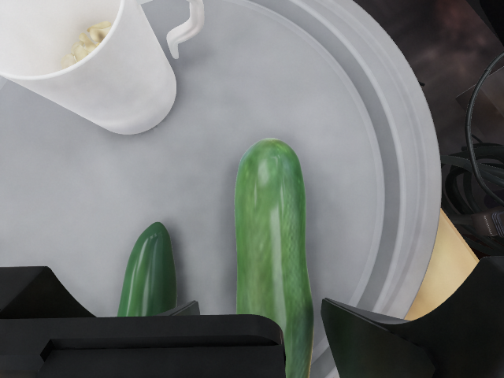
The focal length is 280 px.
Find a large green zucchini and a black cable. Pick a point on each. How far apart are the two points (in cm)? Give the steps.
Large green zucchini: pixel (266, 185), depth: about 14.5 cm
Black cable: pixel (457, 172), depth: about 28.5 cm
Offset in the image plane: about 20.2 cm
Depth offset = 28.5 - 14.5 = 14.0 cm
Total distance = sqrt(offset in the image plane^2 + depth offset^2) = sqrt(20.2^2 + 14.0^2) = 24.6 cm
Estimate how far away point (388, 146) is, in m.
0.18
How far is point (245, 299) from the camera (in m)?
0.14
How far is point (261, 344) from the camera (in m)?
0.04
